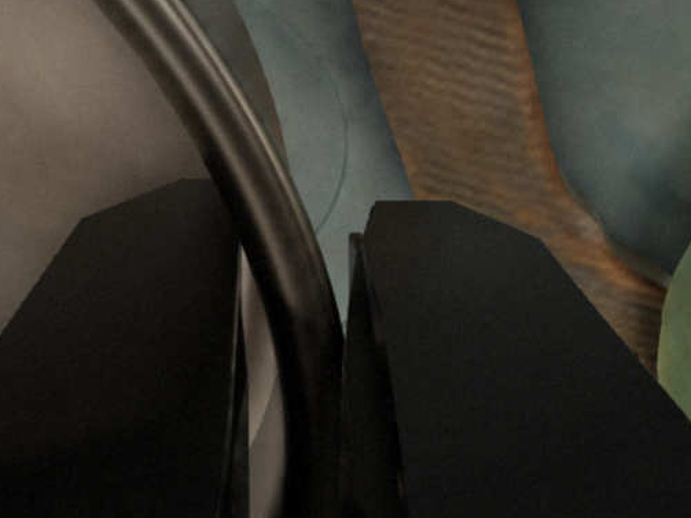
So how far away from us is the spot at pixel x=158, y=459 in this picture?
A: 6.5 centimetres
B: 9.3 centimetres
A
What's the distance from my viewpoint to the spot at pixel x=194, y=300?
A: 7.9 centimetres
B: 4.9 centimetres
A
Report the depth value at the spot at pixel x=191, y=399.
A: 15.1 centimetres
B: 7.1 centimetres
B
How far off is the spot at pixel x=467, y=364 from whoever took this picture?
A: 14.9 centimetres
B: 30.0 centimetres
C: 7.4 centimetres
C
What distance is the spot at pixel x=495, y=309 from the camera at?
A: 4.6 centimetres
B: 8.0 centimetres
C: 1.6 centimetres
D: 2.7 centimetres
B
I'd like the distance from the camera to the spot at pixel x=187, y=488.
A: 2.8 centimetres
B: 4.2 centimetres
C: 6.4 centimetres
C
